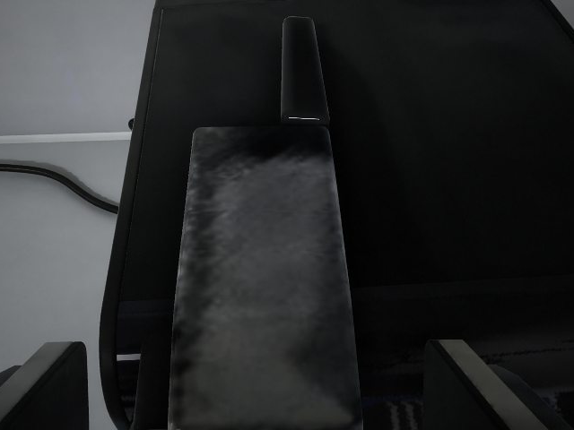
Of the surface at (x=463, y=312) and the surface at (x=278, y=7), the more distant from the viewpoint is the surface at (x=278, y=7).
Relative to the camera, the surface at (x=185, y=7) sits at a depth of twenty-five centimetres.
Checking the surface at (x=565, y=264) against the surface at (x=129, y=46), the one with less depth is the surface at (x=565, y=264).
